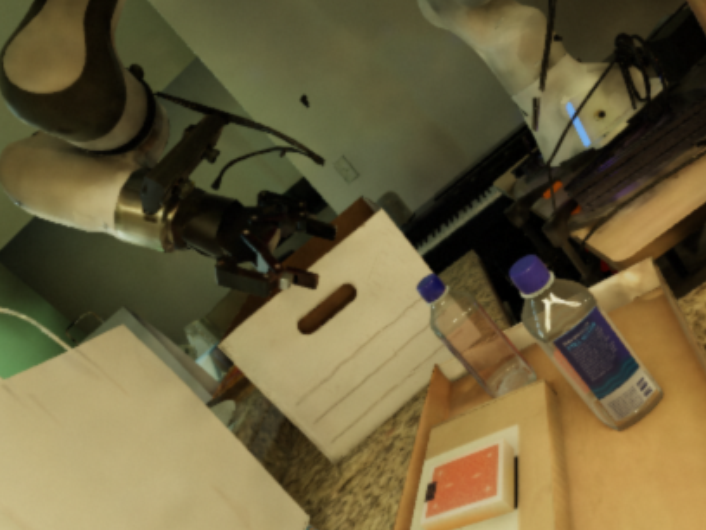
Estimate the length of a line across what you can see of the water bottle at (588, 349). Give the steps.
True size ≈ 6.3 cm
Edges: (560, 372), (617, 327)
Size in the image = √((617 - 560)² + (372 - 327)²) = 73 px
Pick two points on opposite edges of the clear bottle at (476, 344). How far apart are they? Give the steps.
True size ≈ 5.9 cm
Edges: (458, 360), (498, 327)
Size in the image = √((498 - 458)² + (360 - 327)²) = 52 px
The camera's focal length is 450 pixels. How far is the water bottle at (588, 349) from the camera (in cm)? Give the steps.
Distance from the camera = focal length · true size / size in the image = 450 · 6.3 / 73 = 38.8 cm
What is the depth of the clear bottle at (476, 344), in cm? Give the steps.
Distance from the camera = focal length · true size / size in the image = 450 · 5.9 / 52 = 51.1 cm
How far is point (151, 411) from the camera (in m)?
0.493
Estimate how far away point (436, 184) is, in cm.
224.6
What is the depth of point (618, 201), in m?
0.625
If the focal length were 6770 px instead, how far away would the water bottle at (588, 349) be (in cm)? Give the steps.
Distance from the camera = focal length · true size / size in the image = 6770 · 6.3 / 73 = 584.3 cm
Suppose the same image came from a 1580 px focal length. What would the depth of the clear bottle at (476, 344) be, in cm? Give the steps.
Distance from the camera = focal length · true size / size in the image = 1580 · 5.9 / 52 = 179.3 cm
